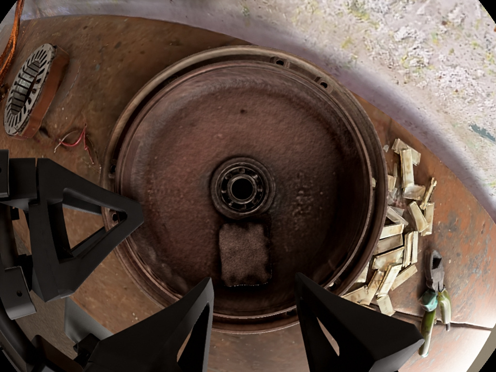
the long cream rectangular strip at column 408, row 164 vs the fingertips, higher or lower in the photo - higher
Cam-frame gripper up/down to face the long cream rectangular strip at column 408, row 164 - up
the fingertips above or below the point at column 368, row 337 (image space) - above
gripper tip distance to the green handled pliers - 22.1 centimetres
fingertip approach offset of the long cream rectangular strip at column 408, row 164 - 6.0 centimetres
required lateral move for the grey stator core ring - left
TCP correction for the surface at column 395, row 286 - right 15.0 centimetres and down 5.9 centimetres
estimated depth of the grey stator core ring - 13.4 centimetres
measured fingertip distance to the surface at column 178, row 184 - 8.6 centimetres
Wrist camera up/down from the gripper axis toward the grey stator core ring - up
